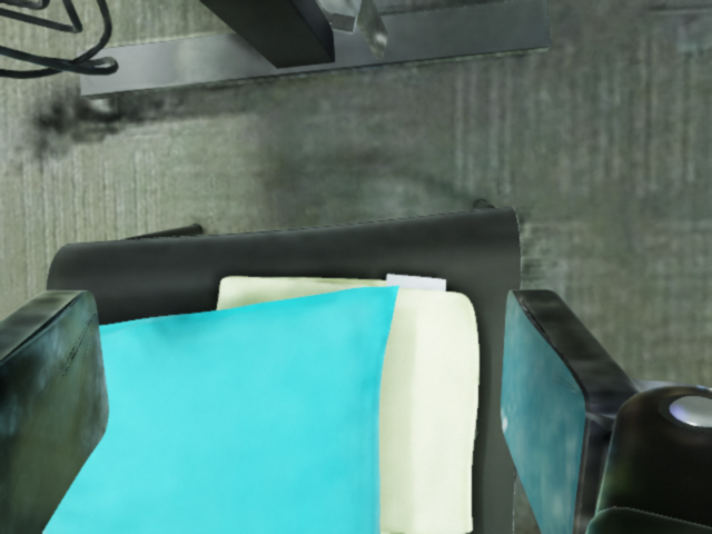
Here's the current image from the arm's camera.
(1) Check: the point at <565, 411> nearer than 200 millimeters to camera?
[A] No
[B] Yes
Solution: [B] Yes
(2) Farther one, the point at <381, 441> or the point at <545, 399>?
[A] the point at <381, 441>
[B] the point at <545, 399>
Solution: [A] the point at <381, 441>
(3) Looking at this photo, what's the depth of the point at <418, 267>?
[A] 390 millimeters
[B] 563 millimeters
Solution: [B] 563 millimeters
(4) Assess if the point at <421, 26> is at a larger distance from the camera than the point at <443, 465>.
[A] No
[B] Yes
Solution: [B] Yes
(5) Range to the point at <37, 527>?
[A] 140 millimeters
[B] 83 millimeters
Solution: [B] 83 millimeters
